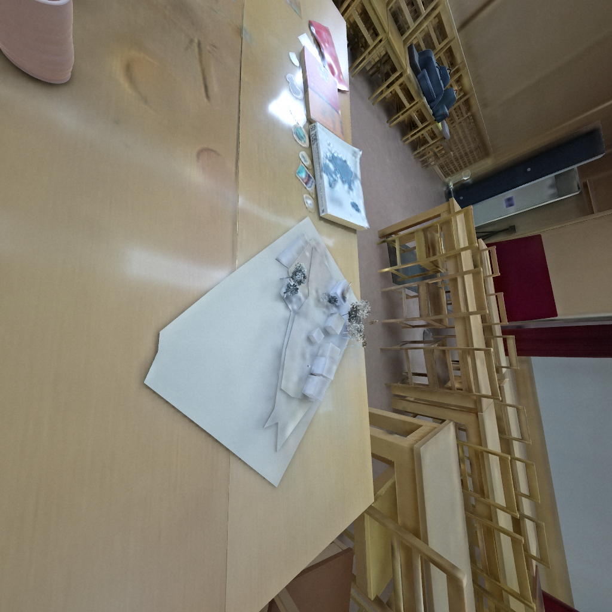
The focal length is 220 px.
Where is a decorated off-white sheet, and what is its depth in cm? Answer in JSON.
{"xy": [245, 349], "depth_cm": 41.7}
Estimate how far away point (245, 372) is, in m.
0.411
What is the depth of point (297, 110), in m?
0.619
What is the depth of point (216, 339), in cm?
38.3
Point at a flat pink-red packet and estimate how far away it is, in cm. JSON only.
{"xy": [331, 55], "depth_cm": 77.0}
